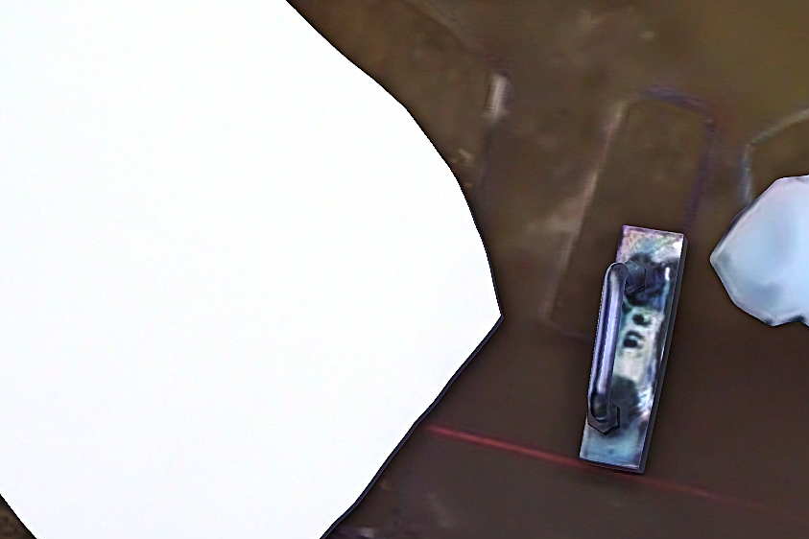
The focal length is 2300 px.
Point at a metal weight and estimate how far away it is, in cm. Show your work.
Location: (654, 263)
Edges: (611, 468), (651, 229)
Size in the image = √((651 - 611)² + (468 - 229)²) = 242 px
Physical size ≈ 19.4 cm
Depth = focal length × physical size / size in the image = 2300 × 19.4 / 242 = 184.4 cm
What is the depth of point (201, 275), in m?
1.918
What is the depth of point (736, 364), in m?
1.808
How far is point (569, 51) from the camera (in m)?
1.894
